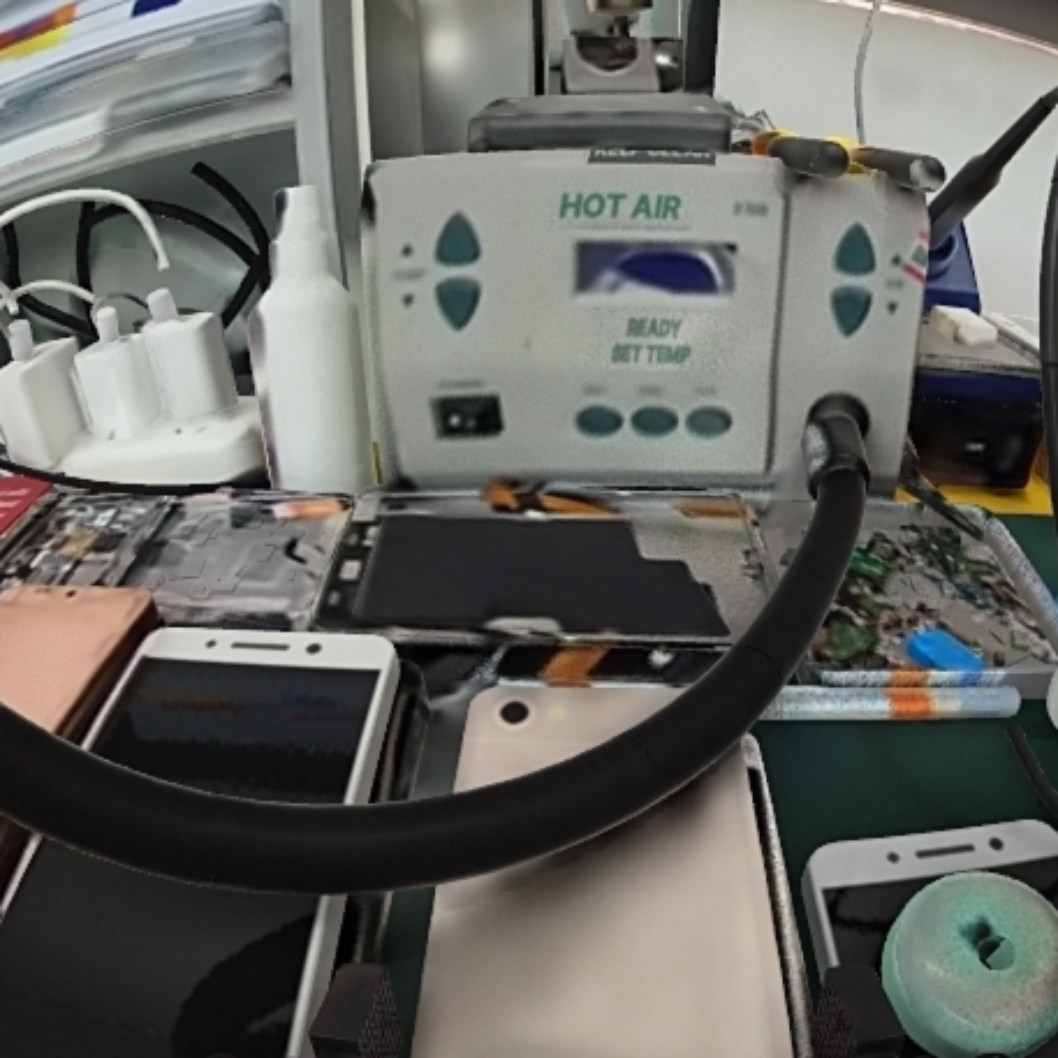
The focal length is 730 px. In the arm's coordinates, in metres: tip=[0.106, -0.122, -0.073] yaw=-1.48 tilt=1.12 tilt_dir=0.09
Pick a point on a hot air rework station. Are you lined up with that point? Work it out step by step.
Hot air rework station: pixel (491, 373)
Where the gripper would land if lowered vertically: (606, 1040)
Offset right in the image ≈ -0.039 m
Offset up in the image ≈ 0.195 m
Image right, in the arm's axes = (cos(yaw), sin(yaw)) = (cos(-1.48), sin(-1.48)) = (0.091, -0.996)
Image up, in the arm's axes = (-sin(yaw), cos(yaw)) = (0.996, 0.091)
Move = offset right × image right + offset up × image up = -0.039 × (0.091, -0.996) + 0.195 × (0.996, 0.091) = (0.191, 0.057) m
New position = tip + move = (0.106, -0.122) + (0.191, 0.057) = (0.297, -0.065) m
Length of the move = √(0.191² + 0.057²) = 0.199 m
Lined up (within 0.02 m)? 0.199 ≥ 0.02, so no
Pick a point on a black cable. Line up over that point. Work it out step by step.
Black cable: pixel (140, 487)
Where the gripper would land if lowered vertically: (606, 1040)
Offset right in the image ≈ -0.187 m
Offset up in the image ≈ 0.184 m
Image right, in the arm's axes = (cos(yaw), sin(yaw)) = (cos(-1.48), sin(-1.48)) = (0.091, -0.996)
Image up, in the arm's axes = (-sin(yaw), cos(yaw)) = (0.996, 0.091)
Move = offset right × image right + offset up × image up = -0.187 × (0.091, -0.996) + 0.184 × (0.996, 0.091) = (0.166, 0.203) m
New position = tip + move = (0.106, -0.122) + (0.166, 0.203) = (0.272, 0.081) m
Length of the move = √(0.166² + 0.203²) = 0.262 m
Lined up already (within 0.02 m)? 0.262 ≥ 0.02, so no
